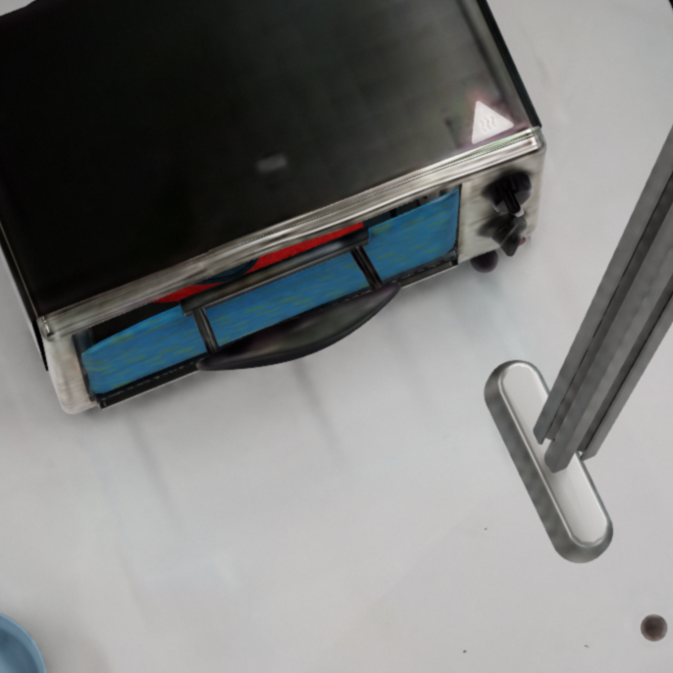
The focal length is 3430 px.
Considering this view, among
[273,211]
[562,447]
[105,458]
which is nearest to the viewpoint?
[562,447]

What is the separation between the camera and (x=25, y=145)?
2.318 metres

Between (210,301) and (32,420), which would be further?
(32,420)

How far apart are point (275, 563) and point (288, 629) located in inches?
1.90

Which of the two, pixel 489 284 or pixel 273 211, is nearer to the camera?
pixel 273 211

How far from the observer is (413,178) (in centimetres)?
232.1

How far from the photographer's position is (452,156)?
7.626 feet

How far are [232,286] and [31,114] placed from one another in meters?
0.180

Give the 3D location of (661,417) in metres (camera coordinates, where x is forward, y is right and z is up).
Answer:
(2.490, 0.237, -0.059)

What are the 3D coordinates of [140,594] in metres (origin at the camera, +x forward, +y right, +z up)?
(2.453, -0.140, -0.184)

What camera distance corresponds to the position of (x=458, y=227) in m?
2.422

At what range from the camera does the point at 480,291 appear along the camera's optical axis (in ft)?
8.221

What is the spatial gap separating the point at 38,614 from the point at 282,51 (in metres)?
0.444

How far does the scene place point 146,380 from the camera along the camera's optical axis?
2427 mm

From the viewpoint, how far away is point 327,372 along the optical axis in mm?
2490

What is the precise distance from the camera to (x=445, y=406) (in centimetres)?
248.7

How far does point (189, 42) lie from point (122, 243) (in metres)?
0.148
